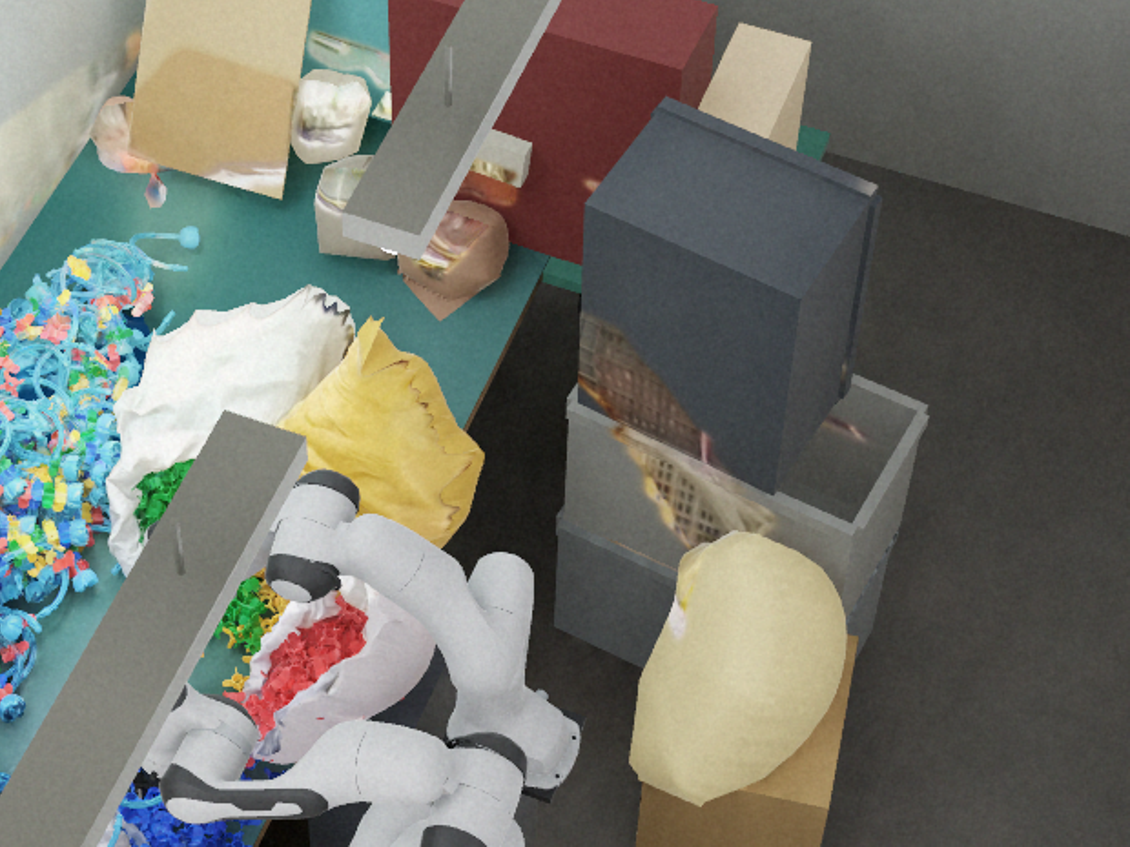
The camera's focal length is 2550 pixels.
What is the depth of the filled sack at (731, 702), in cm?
478.2
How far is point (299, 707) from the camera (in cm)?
438.8
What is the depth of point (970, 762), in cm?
533.3
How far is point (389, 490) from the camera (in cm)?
459.4
